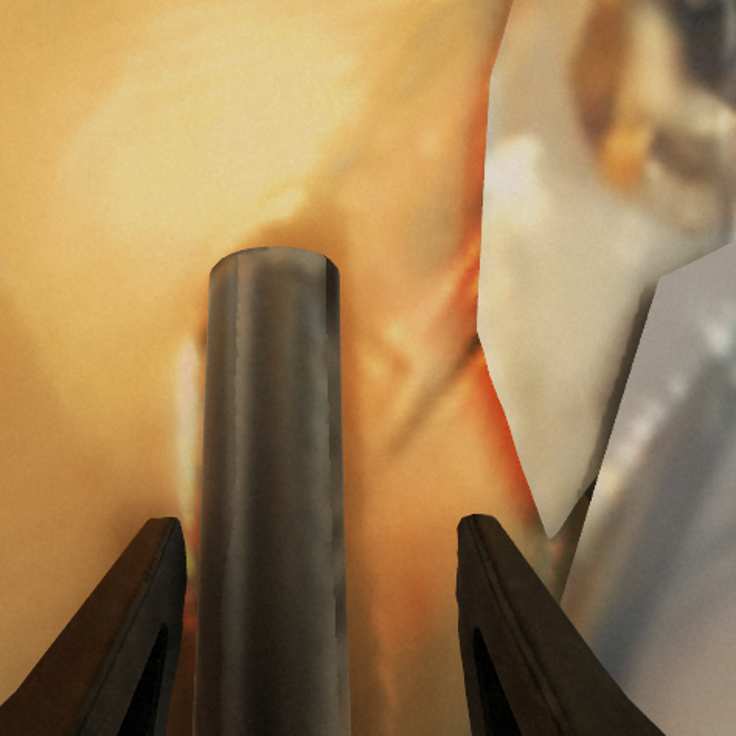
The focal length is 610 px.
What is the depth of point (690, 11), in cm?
16.5
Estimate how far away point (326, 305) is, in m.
0.111
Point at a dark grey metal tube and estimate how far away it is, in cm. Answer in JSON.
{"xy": [267, 564], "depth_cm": 9.8}
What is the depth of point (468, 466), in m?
0.133
